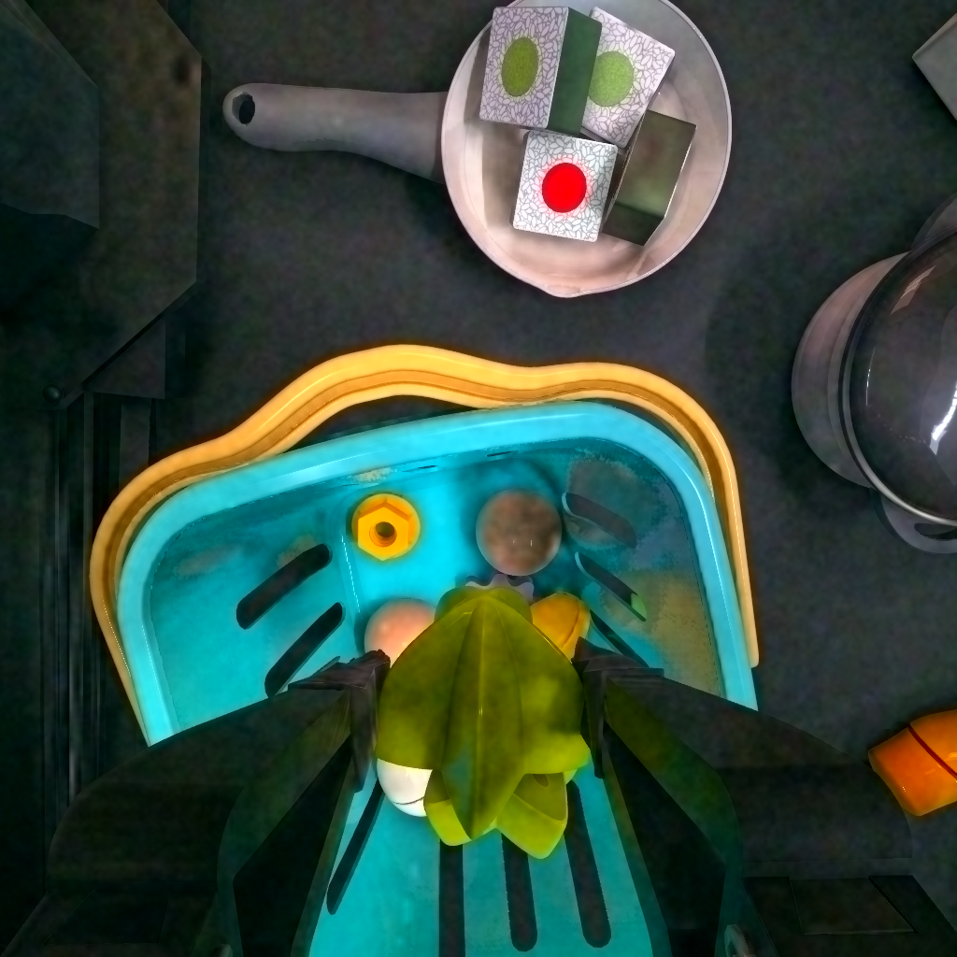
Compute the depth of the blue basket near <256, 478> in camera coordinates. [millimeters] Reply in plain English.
From the viewpoint of this photo, the blue basket near <256, 478> is 161 millimeters away.
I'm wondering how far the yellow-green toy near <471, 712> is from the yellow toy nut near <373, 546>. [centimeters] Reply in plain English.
The direct distance between the yellow toy nut near <373, 546> and the yellow-green toy near <471, 712> works out to 17.5 centimeters.
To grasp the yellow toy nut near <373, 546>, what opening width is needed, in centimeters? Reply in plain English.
A gripper closing on the yellow toy nut near <373, 546> needs an opening of about 3.4 centimeters.
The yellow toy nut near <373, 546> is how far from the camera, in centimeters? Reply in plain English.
In this image, the depth of the yellow toy nut near <373, 546> is roughly 28.4 centimeters.
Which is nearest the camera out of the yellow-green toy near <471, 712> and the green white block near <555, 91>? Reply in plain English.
In this photo, of the yellow-green toy near <471, 712> and the green white block near <555, 91>, the one closer to the camera is the yellow-green toy.
